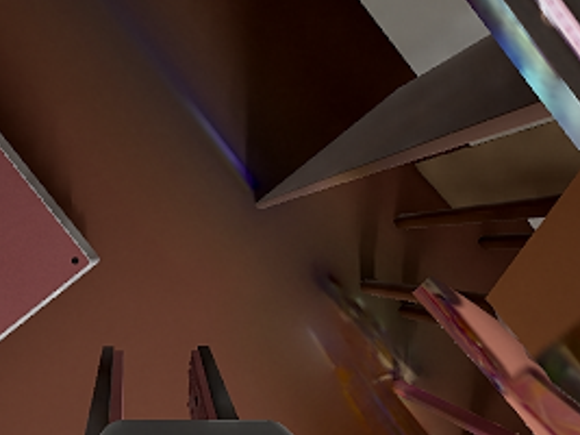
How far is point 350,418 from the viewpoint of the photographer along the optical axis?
43.85 inches

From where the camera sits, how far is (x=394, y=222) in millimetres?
1185

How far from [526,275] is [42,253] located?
2.273ft

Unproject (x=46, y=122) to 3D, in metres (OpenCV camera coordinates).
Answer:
(-0.565, -0.232, 0.886)

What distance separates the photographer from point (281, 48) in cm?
111.3

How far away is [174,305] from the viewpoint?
970mm

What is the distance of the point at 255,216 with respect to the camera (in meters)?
1.060

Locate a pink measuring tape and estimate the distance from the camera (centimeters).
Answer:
(559, 16), 36.1 centimeters

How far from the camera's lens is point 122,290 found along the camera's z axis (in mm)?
924

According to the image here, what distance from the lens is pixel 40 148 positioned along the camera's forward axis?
2.871 feet

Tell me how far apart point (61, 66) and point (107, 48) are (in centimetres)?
11.5

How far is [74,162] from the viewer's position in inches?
35.60

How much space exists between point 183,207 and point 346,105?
458 millimetres

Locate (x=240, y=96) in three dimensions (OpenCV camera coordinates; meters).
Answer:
(-0.142, -0.284, 1.067)
